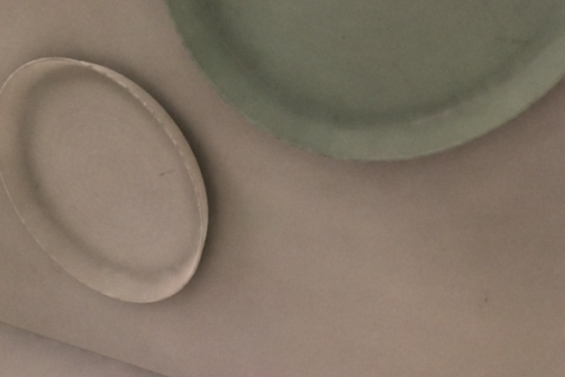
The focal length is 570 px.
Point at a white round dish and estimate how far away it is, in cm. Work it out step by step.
Pixel: (126, 188)
Opposite edges: (19, 67), (183, 286)
Apparent size = √((183 - 19)² + (286 - 67)²) = 274 px
Actual size ≈ 18.5 cm
Distance = focal length × actual size / apparent size = 570 × 18.5 / 274 = 38.5 cm
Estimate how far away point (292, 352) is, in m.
0.400
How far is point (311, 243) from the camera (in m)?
0.346
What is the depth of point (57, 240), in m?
0.460
